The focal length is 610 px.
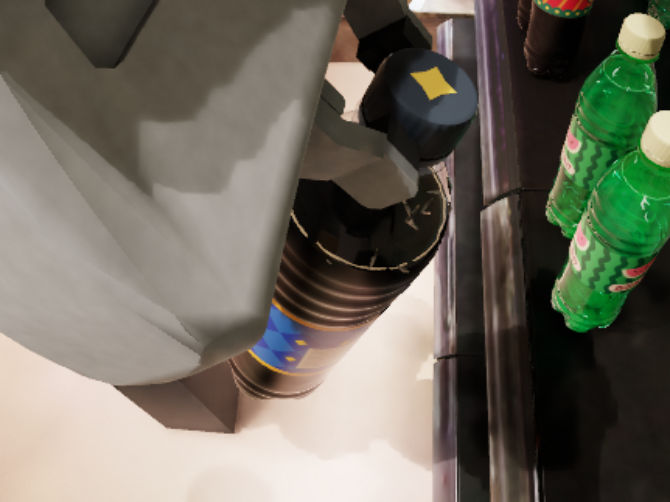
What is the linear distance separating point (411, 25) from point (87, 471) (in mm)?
1179

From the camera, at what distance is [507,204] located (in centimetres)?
58.2

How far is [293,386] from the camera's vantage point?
30.3 cm

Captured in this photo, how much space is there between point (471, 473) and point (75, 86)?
0.881 m

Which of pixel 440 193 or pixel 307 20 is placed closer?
pixel 307 20

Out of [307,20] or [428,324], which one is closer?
[307,20]

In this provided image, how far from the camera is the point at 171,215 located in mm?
81

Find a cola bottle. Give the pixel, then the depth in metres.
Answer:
[563, 34], 0.590 metres

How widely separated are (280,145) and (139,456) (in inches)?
45.60

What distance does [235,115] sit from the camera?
95 millimetres

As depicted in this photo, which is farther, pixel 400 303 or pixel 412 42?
pixel 400 303

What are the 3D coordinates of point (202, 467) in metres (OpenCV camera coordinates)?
(-0.259, 0.399, 1.093)

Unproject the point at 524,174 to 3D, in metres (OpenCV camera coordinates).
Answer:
(0.188, -0.077, 0.588)

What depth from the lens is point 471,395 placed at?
91.1 cm

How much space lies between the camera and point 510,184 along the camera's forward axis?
1.939 ft

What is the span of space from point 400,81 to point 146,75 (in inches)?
3.48

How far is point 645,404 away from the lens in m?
0.453

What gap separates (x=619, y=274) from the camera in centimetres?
39.2
